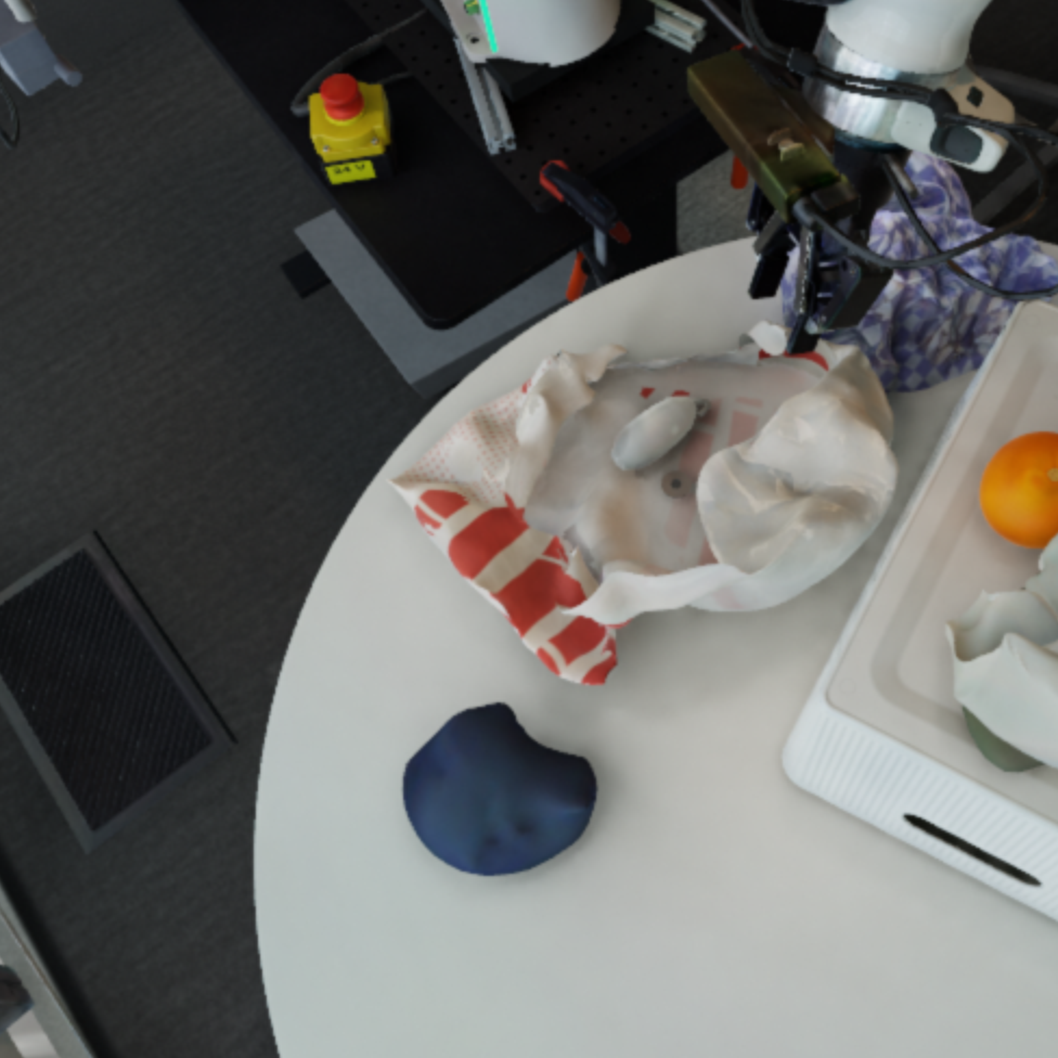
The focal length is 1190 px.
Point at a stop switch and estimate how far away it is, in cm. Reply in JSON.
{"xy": [337, 115], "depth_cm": 111.7}
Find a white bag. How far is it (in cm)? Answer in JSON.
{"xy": [588, 519], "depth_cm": 95.6}
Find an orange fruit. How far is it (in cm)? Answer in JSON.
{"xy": [1050, 467], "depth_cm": 75.6}
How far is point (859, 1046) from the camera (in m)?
0.807
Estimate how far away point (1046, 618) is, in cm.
70.8
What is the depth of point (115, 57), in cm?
231.0
